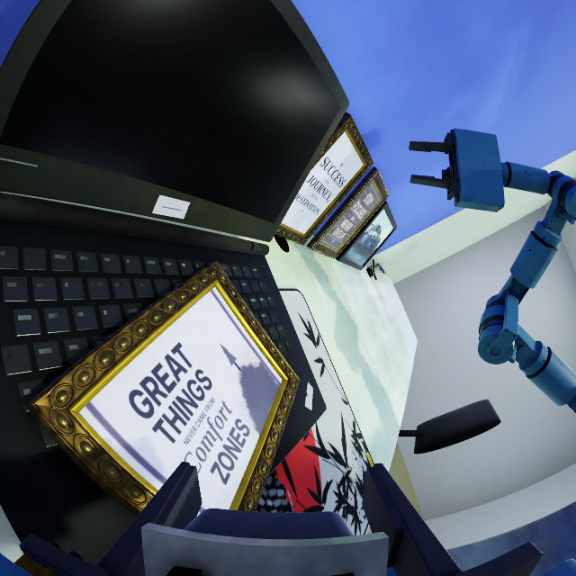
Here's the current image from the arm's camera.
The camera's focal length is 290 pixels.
Operator: What's the distance from my viewpoint to the black office chair at (434,434) in centimetres? Digits only.
Robot: 148.2
Operator: Work out how far pixel (214,269) is from the camera's viewpoint. Give it in centimetres. Digits only.
Robot: 26.2
Operator: Pixel (22,313) is how far from the camera in centimetres? Digits only.
Robot: 10.8
Operator: I want to know how far pixel (364,503) is from the camera. Give it in centimetres. Digits only.
Robot: 9.9
Operator: farther from camera: pixel (6,397) or pixel (215,479)?
Robot: pixel (215,479)
Operator: Pixel (128,435) — depth in centimetres? Digits only.
Robot: 12.8
Operator: distance the black office chair at (434,434) and pixel (22,313)
Give it in centimetres. Digits only.
Robot: 194.7
Operator: Tell me how far into the scene pixel (266,139) sits, measured from the camera. Give it in centimetres. Digits only.
Robot: 26.2
